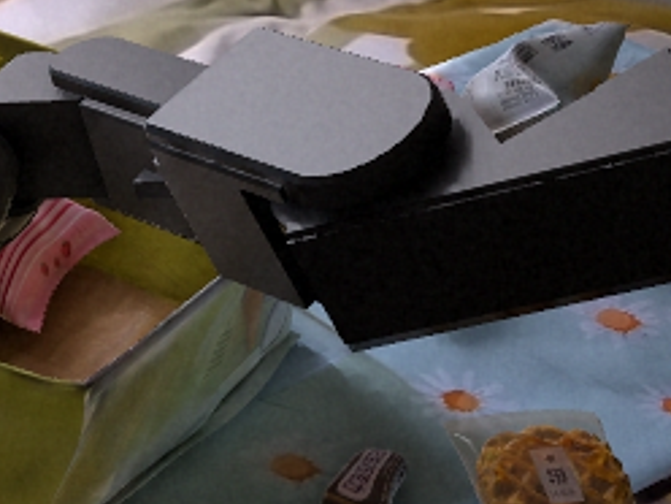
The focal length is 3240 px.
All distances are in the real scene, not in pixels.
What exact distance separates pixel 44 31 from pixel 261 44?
114.4cm

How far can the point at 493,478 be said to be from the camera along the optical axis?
5.948 feet

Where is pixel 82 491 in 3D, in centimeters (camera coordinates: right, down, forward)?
(-13.4, 12.7, 171.4)

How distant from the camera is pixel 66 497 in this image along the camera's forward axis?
1705 mm

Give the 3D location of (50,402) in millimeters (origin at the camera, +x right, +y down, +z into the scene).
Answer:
(-146, 77, 1660)

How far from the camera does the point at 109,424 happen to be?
5.568ft

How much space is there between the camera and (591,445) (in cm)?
183.9

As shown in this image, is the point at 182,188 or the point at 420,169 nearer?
the point at 420,169

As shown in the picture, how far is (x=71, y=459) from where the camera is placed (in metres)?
1.675

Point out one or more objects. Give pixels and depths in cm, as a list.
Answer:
- brown chocolate candy (363,489): 180.0 cm

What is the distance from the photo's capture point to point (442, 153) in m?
1.422

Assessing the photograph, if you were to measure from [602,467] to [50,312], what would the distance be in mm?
339

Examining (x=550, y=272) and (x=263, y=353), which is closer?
(x=550, y=272)

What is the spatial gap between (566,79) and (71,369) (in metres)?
0.439

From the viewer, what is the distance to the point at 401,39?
261.4 centimetres

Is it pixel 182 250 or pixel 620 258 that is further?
pixel 182 250

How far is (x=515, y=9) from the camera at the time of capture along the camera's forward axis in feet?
8.769

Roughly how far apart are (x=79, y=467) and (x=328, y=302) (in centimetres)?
29.9
